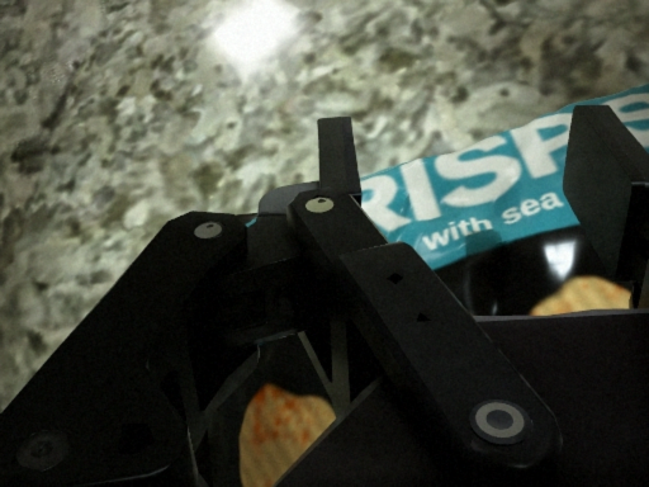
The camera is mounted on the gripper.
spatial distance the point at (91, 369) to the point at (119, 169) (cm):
26.8
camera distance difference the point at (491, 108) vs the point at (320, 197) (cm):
17.1
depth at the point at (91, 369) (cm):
9.1
